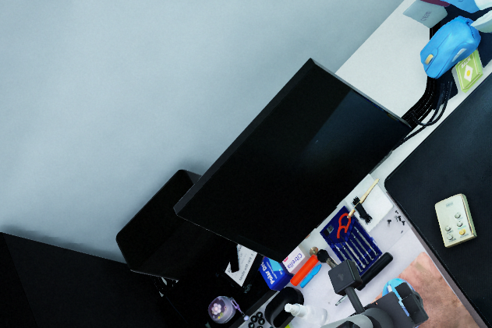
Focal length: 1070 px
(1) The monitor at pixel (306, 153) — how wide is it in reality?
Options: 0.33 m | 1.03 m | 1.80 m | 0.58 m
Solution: 0.33 m
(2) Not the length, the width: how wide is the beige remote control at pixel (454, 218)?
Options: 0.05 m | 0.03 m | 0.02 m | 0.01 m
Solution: 0.05 m
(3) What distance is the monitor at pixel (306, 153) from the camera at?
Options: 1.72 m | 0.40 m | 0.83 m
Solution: 1.72 m
